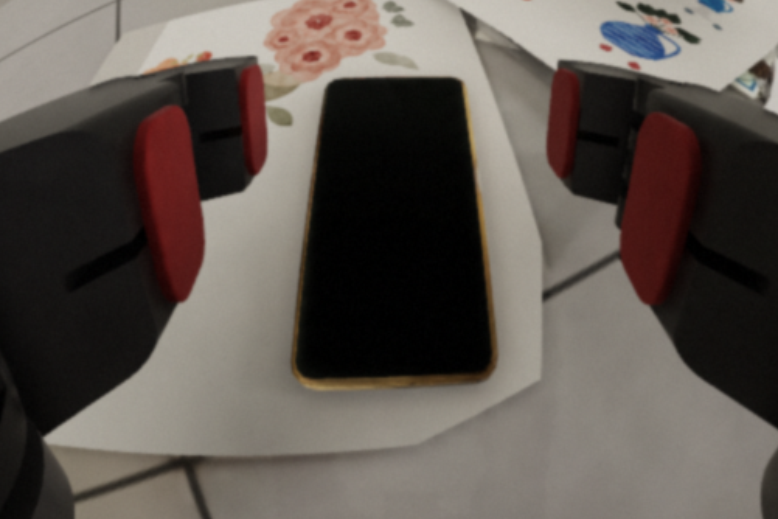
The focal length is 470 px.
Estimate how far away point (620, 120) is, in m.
0.122
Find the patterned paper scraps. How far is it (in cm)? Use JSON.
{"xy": [746, 83], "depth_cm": 27.7}
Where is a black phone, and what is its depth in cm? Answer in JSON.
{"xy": [389, 258], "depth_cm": 19.0}
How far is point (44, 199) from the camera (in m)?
0.049
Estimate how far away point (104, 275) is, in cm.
6.0
